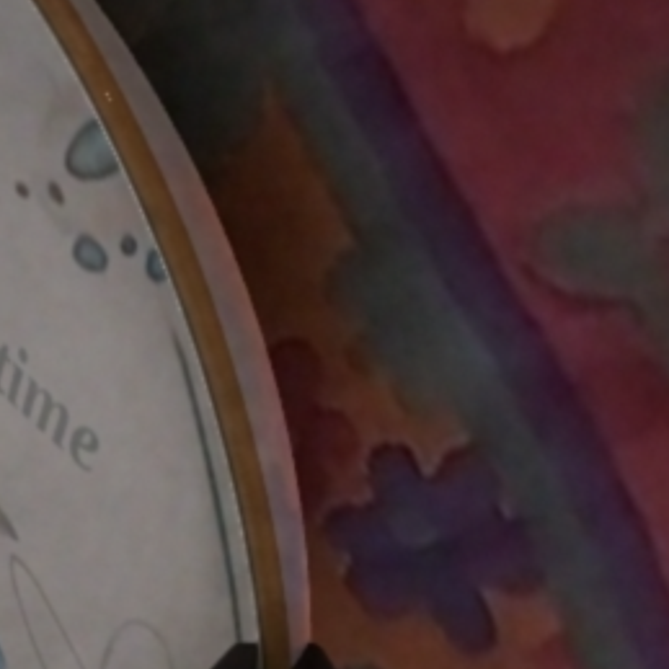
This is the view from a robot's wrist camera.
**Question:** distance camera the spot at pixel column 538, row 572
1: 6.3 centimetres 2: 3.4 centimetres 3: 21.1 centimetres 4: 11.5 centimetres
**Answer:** 4

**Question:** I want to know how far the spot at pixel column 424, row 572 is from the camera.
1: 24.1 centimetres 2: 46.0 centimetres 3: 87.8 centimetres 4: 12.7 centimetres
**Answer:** 4

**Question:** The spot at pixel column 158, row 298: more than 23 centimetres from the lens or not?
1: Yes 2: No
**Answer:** 2

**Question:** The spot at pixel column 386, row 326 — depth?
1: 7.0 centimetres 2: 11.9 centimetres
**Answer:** 2

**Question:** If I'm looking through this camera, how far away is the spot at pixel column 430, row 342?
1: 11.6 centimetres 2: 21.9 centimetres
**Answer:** 1

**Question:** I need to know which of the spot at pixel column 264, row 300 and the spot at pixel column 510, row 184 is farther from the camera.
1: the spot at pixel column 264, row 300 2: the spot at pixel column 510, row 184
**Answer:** 1

